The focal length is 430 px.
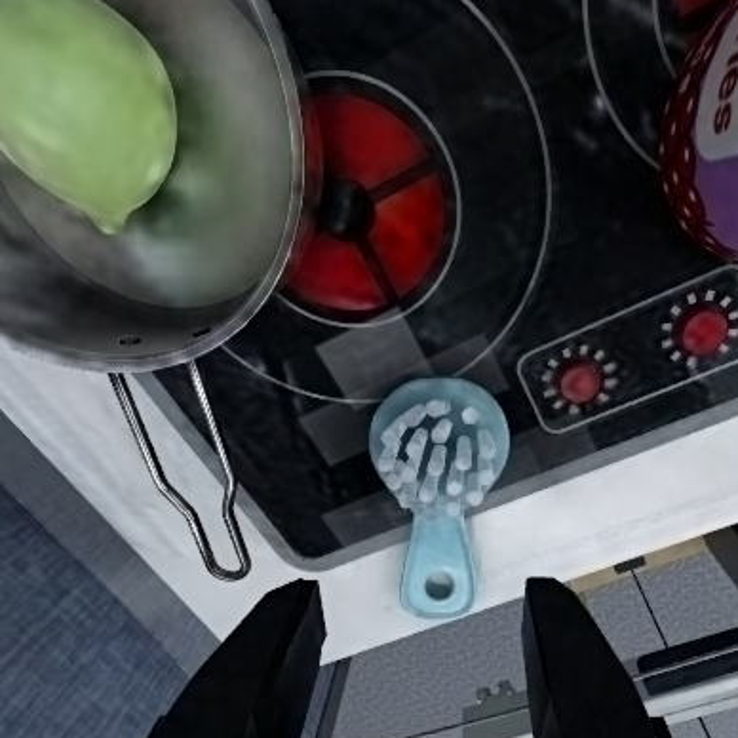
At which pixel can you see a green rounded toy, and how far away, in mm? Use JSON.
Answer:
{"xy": [71, 105], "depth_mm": 94}

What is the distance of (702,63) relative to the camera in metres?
0.078

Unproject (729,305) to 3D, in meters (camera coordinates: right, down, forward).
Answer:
(0.102, -0.018, 0.101)

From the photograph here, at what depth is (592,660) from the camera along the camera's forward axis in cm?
7.4

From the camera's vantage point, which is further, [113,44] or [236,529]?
[236,529]

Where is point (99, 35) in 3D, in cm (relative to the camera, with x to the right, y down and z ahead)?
(-4.4, -5.9, 9.3)

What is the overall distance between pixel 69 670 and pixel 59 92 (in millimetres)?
236

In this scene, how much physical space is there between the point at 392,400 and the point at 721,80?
0.100 meters

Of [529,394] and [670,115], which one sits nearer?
[670,115]

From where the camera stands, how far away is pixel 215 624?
188 millimetres

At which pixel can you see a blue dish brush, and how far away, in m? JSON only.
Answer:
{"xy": [451, 425], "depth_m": 0.120}

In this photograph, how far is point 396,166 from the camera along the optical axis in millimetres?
112

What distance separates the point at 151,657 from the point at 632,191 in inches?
11.94

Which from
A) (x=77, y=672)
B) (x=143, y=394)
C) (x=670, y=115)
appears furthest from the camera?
(x=77, y=672)

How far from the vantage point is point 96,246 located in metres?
0.136

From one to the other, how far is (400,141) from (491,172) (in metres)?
0.024

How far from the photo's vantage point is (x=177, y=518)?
172 millimetres

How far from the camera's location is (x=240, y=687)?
0.278 feet

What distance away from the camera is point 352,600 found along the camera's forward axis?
17.0 cm
